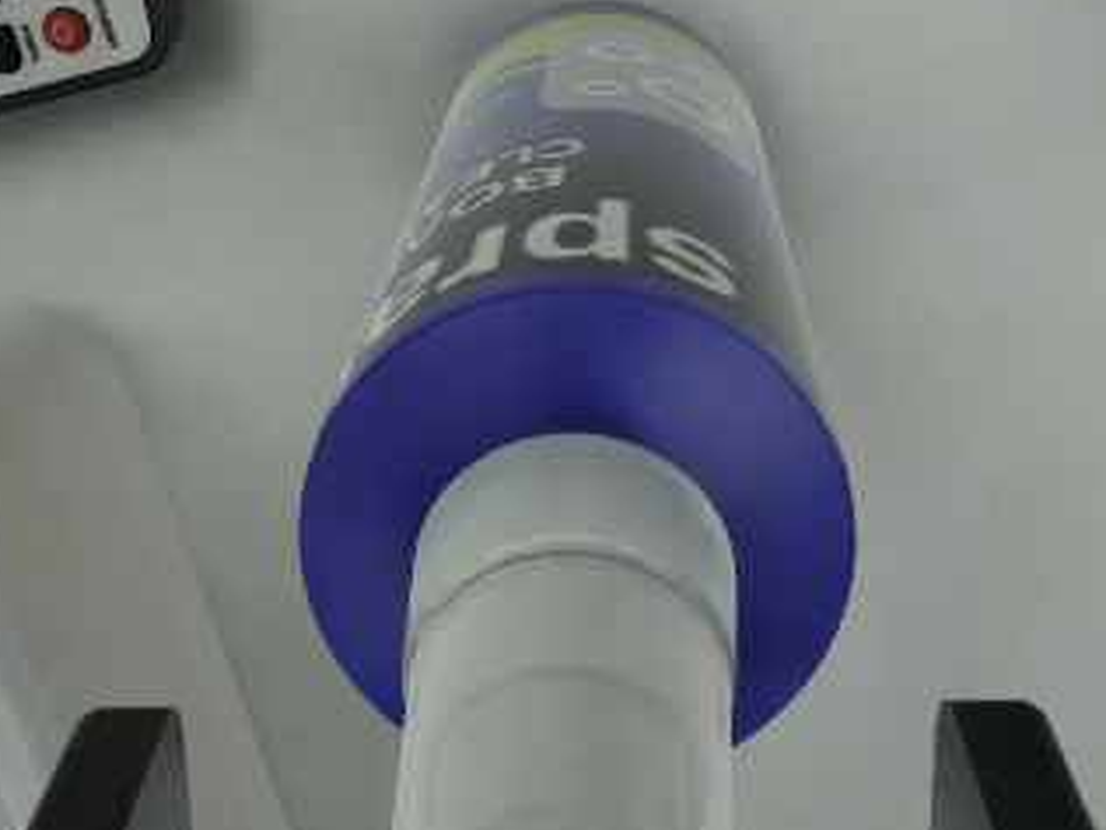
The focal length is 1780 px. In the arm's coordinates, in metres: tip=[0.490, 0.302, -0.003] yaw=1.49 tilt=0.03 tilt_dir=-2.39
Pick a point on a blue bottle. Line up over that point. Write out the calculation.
Blue bottle: at (561, 229)
Where the gripper would land: (582, 573)
Offset right in the picture ≈ -0.003 m
Offset up in the picture ≈ 0.024 m
Picture right, in the arm's axes = (cos(yaw), sin(yaw)) = (cos(1.49), sin(1.49)) = (0.081, 0.997)
Picture up, in the arm's axes = (-sin(yaw), cos(yaw)) = (-0.997, 0.081)
Move = offset right × picture right + offset up × picture up = -0.003 × (0.081, 0.997) + 0.024 × (-0.997, 0.081) = (-0.024, -0.001) m
Target = tip + move = (0.490, 0.302) + (-0.024, -0.001) = (0.466, 0.301) m
Length of the move = √((-0.024)² + (-0.001)²) = 0.024 m
Lined up before the move (within 0.02 m)? 0.024 ≥ 0.02, so no
